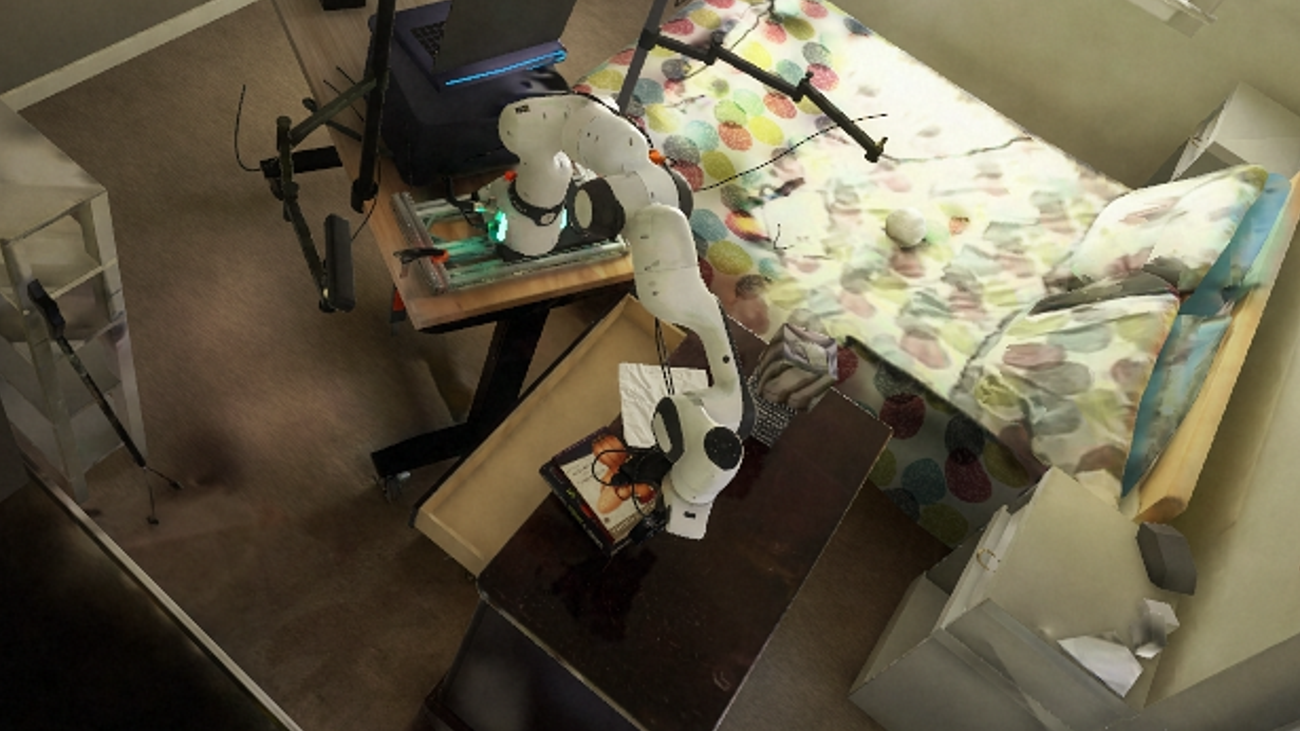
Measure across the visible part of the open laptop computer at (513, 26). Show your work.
Actual span ~ 40.1 cm
Edges: (405, 54), (572, 11)
Span in the image = sqrt((572 - 405)**2 + (54 - 11)**2) = 172 px
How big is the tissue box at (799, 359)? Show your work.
Actual span ~ 16.1 cm
Edges: (786, 405), (809, 329)
Span in the image = sqrt((809 - 786)**2 + (405 - 329)**2) = 79 px
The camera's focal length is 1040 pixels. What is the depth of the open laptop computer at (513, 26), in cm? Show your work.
Depth = focal length * actual span / span in the image = 1040 * 40.1 / 172 = 242.5 cm
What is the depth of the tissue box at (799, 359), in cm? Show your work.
Depth = focal length * actual span / span in the image = 1040 * 16.1 / 79 = 211.9 cm
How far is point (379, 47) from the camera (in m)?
2.055
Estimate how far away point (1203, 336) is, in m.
2.826
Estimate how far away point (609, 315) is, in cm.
241.5
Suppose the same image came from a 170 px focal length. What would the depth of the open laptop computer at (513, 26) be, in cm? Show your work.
Depth = focal length * actual span / span in the image = 170 * 40.1 / 172 = 39.6 cm
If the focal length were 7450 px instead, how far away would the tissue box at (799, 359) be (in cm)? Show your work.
Depth = focal length * actual span / span in the image = 7450 * 16.1 / 79 = 1518.3 cm
